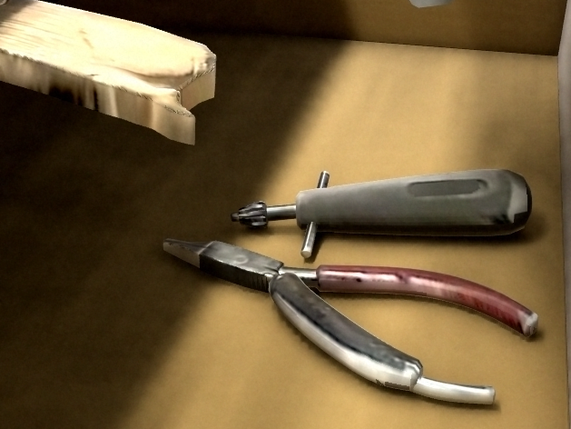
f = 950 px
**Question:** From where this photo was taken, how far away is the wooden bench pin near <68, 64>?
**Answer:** 9.7 inches

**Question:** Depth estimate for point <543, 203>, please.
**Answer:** 16.9 inches

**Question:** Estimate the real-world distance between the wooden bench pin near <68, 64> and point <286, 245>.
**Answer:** 6.6 inches

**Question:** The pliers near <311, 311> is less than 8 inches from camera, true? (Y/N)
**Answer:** N

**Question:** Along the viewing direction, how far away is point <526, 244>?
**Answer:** 15.7 inches

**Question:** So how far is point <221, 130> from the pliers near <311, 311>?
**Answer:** 7.1 inches

